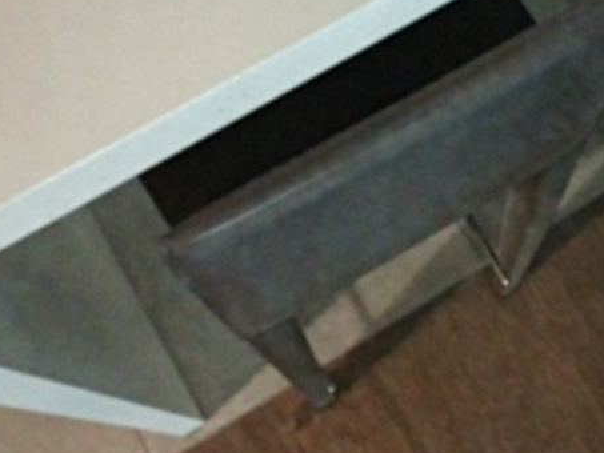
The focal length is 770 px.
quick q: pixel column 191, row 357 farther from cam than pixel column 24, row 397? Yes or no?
yes

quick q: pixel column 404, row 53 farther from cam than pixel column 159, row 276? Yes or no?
no

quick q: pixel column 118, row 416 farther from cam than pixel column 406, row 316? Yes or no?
no

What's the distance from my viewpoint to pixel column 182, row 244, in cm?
45.5 centimeters

